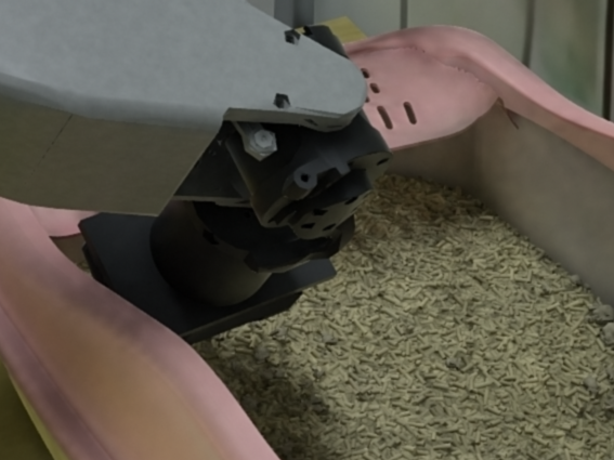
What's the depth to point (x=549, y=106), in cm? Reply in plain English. The camera sees point (x=549, y=106) at a depth of 136.4cm.
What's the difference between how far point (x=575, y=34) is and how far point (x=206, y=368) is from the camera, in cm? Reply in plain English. Depth-wise, point (x=575, y=34) exceeds point (x=206, y=368) by 28.3cm.
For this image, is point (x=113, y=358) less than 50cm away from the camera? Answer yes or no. No.
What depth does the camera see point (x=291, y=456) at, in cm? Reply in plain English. The depth at point (x=291, y=456) is 130.7cm.
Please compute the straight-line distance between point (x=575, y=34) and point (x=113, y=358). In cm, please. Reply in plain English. Between point (x=575, y=34) and point (x=113, y=358), the distance is 36.0cm.
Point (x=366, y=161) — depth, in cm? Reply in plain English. Point (x=366, y=161) has a depth from the camera of 113.9cm.
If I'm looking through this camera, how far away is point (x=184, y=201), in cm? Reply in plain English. Point (x=184, y=201) lies at roughly 119.7cm from the camera.
